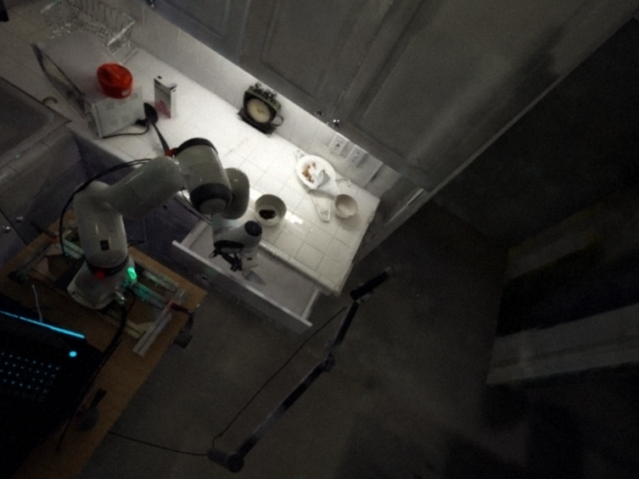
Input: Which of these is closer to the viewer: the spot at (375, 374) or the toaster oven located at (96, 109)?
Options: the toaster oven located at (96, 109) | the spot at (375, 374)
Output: the toaster oven located at (96, 109)
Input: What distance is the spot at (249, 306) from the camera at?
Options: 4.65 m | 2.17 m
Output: 2.17 m
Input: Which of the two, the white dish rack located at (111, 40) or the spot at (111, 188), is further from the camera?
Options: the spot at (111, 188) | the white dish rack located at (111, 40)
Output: the white dish rack located at (111, 40)
